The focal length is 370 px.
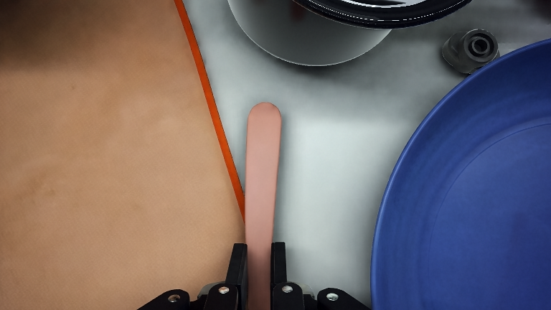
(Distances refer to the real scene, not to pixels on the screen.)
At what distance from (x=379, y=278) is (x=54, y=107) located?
0.203 meters

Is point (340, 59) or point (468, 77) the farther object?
point (340, 59)

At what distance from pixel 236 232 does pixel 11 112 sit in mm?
149

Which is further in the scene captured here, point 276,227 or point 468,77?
point 276,227

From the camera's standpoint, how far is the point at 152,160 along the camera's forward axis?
21.5 centimetres

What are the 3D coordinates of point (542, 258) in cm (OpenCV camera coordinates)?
(14.6, 5.7, 20.4)

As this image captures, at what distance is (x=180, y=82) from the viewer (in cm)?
22.1

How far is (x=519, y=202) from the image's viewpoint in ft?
0.684

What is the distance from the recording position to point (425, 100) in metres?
0.221

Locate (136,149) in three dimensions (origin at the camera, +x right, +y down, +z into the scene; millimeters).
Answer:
(-80, -3, 215)

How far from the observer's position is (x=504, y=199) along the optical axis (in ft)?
0.684

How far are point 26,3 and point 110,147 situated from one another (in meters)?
0.105

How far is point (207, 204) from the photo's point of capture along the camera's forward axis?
0.211 m

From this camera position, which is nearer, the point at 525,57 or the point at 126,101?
the point at 525,57

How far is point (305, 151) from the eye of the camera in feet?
0.712

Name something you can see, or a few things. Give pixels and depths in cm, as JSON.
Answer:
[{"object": "pink utensil", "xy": [263, 212], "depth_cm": 19.5}]

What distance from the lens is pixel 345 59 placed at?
20.6 centimetres

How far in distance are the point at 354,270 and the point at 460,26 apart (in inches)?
6.28
